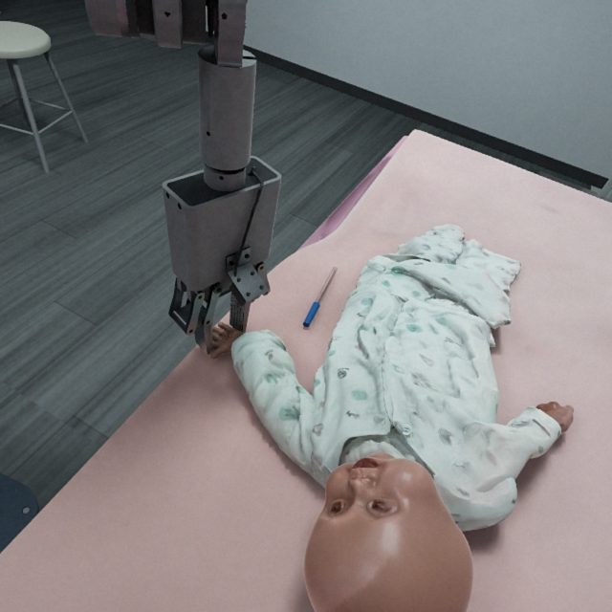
Given the spot at pixel (103,547) and the spot at pixel (538,530), return the one closer to the camera.
spot at pixel (103,547)
depth from camera for the spot at pixel (373,591)
Answer in millimetres.
291
which is deeper the spot at pixel (473,233) or the spot at pixel (68,577)
spot at pixel (473,233)
The baby doll at (376,412) is how far from the camera (millimetres)?
430
What's the distance from my viewpoint to the spot at pixel (381,400) (millimetres)?
432
I'd like to know the distance between the spot at pixel (473,233) and the baby doll at (376,412). Answer in millimetres.
477
